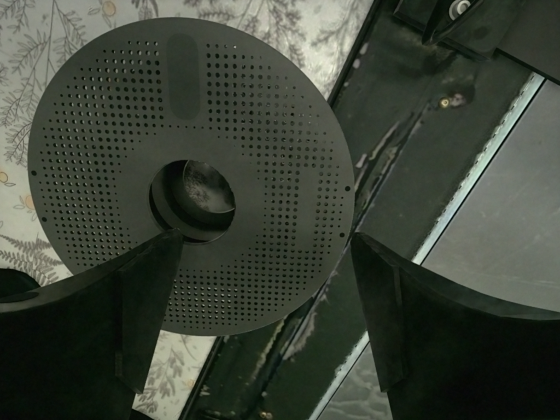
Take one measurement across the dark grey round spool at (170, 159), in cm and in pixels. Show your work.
Real size ≈ 19.7 cm
Opposite edges: (48, 83), (336, 263)
Size in the image = √((336 − 48)² + (263 − 83)²) = 340 px
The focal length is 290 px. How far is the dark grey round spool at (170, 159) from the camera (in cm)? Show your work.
Depth = focal length × real size ÷ size in the image = 290 × 19.7 ÷ 340 = 16.8 cm
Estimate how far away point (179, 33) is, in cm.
15.2
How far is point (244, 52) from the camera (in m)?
0.153
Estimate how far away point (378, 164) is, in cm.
23.5
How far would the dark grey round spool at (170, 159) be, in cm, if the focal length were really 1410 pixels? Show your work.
Depth = focal length × real size ÷ size in the image = 1410 × 19.7 ÷ 340 = 81.7 cm
